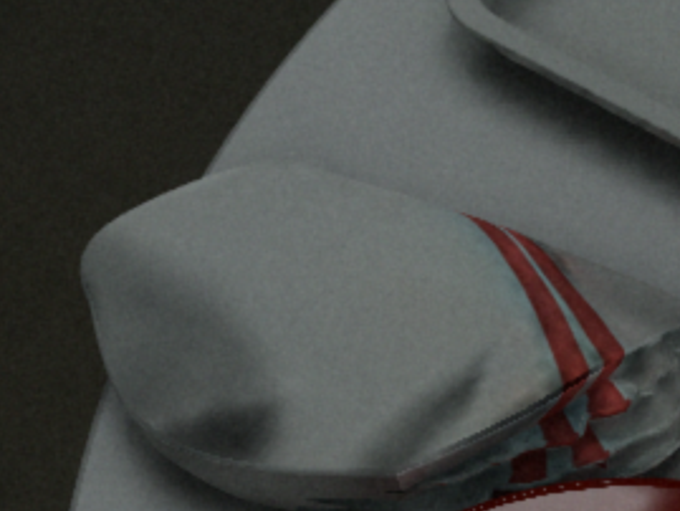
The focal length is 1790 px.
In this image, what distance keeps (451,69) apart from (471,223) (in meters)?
0.112

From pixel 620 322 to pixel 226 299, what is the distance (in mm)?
132

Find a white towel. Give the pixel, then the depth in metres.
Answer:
(537, 347), 0.571 metres

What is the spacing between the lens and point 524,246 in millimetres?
609

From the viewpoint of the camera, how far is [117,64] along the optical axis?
1.781 metres

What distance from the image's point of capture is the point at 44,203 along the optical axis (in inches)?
66.43

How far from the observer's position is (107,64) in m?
1.783

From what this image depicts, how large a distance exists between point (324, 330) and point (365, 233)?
44 millimetres

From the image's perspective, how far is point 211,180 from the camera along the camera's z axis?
25.66 inches

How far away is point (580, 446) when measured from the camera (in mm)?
573

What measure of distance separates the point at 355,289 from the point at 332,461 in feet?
0.201

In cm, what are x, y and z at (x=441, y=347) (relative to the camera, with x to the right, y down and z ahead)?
(3.3, 3.0, 57.5)

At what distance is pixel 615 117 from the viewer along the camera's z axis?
680mm

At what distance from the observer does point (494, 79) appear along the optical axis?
702 mm

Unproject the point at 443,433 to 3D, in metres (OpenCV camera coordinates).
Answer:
(0.032, 0.056, 0.559)
